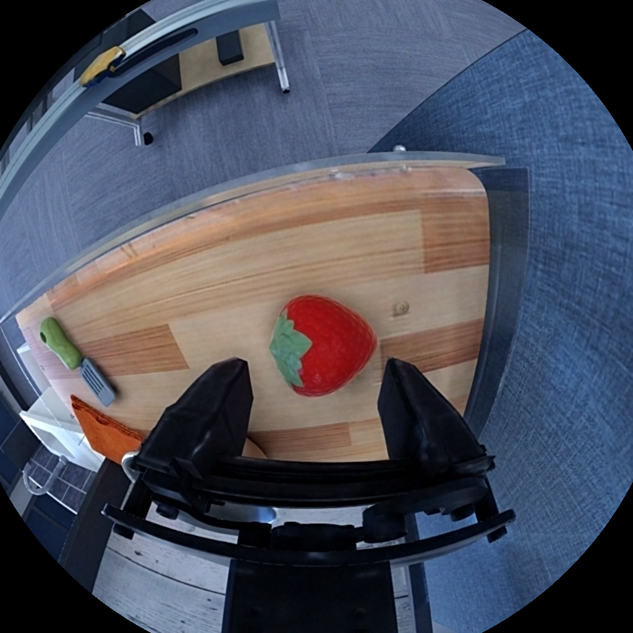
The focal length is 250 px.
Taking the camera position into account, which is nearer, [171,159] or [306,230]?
[306,230]

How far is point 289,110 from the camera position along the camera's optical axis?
19.93 inches

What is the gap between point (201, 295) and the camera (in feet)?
0.36

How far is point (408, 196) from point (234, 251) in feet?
0.26

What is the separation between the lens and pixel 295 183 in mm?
90

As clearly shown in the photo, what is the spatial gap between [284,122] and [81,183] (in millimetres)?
801

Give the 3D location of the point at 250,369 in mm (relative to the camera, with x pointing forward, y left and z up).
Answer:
(131, 36, -30)

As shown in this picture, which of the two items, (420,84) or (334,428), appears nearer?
(334,428)

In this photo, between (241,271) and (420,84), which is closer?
(241,271)

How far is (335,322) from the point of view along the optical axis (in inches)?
3.27

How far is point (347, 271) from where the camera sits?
10.7 cm

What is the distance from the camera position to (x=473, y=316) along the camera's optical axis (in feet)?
0.39

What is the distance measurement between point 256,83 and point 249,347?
76.5cm

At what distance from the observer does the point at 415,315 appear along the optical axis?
0.12 m

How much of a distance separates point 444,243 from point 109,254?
17.3 cm

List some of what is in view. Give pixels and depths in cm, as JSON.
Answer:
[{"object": "orange cloth", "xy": [96, 428], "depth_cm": 16.1}, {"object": "red toy", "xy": [311, 328], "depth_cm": 8.1}]

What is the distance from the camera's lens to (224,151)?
55.2cm

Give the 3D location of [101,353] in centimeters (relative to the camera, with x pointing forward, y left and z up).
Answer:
(12.7, 15.3, -2.7)
